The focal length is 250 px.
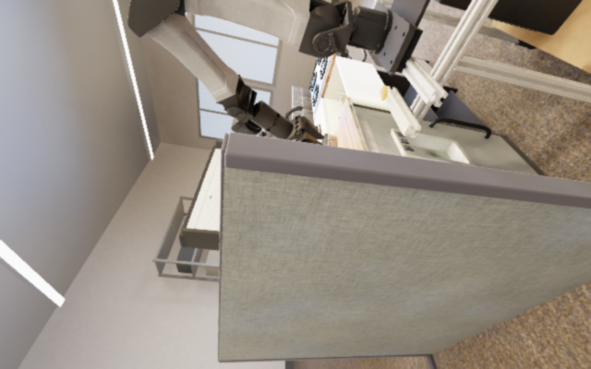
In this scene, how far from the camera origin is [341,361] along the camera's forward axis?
5.602 ft

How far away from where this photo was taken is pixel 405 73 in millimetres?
401

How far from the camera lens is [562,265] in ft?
1.570

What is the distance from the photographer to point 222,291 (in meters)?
0.455

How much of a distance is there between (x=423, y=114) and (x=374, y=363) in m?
1.390

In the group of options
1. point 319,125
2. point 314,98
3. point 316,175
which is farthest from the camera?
point 314,98

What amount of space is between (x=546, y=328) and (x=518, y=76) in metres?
0.624

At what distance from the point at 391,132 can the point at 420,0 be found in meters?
0.292

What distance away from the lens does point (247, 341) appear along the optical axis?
677mm

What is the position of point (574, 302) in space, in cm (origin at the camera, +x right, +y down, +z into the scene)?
(62.0, 26.1, 56.5)

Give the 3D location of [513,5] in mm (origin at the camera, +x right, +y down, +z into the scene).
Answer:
(421, -345, 491)

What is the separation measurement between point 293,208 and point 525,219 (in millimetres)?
335

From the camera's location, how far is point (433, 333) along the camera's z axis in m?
0.746

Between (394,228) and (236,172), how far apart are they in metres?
0.231

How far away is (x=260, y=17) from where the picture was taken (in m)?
0.422

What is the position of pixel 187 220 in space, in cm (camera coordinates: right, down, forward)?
(-25.3, 8.4, 60.0)

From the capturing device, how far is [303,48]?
1.490ft

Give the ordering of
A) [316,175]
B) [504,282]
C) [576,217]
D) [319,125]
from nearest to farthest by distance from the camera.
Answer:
[316,175] < [576,217] < [504,282] < [319,125]

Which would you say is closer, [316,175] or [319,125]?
[316,175]

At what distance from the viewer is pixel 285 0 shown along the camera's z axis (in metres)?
0.415

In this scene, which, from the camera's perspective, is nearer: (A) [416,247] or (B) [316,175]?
(B) [316,175]

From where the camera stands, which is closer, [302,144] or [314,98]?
[302,144]

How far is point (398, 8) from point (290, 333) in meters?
0.746
